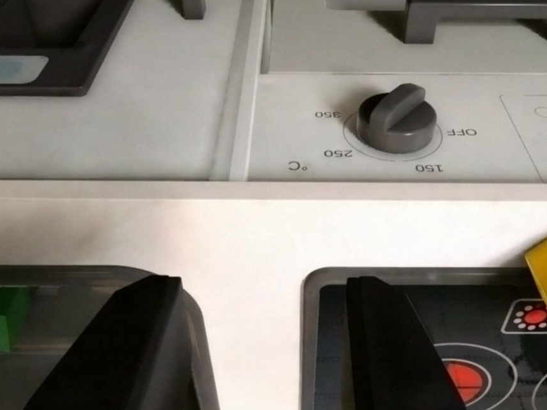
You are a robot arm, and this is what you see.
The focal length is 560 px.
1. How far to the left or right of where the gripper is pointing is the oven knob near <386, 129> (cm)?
Roughly 4.7 centimeters right for the oven knob near <386, 129>.
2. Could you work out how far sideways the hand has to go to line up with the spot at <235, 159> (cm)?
2.5 centimeters left, more or less.
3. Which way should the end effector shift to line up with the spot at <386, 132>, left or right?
That's right.
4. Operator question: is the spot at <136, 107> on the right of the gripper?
no
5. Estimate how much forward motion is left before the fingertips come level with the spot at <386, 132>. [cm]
I'd say 16.3 centimeters.
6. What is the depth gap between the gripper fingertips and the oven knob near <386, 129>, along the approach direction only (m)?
0.163 meters ahead.
